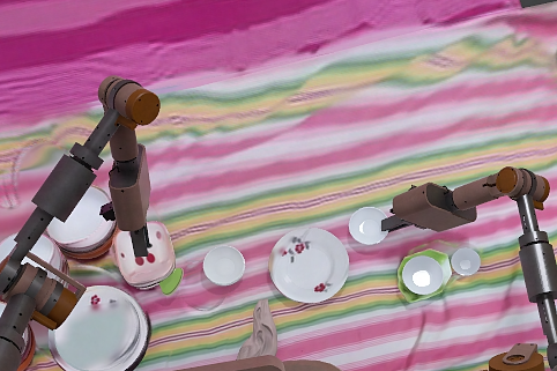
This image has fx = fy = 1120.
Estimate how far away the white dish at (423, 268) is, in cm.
215.8
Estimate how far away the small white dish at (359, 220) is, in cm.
218.3
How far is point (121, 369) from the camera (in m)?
2.024
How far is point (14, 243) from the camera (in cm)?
207.7
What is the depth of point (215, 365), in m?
1.287
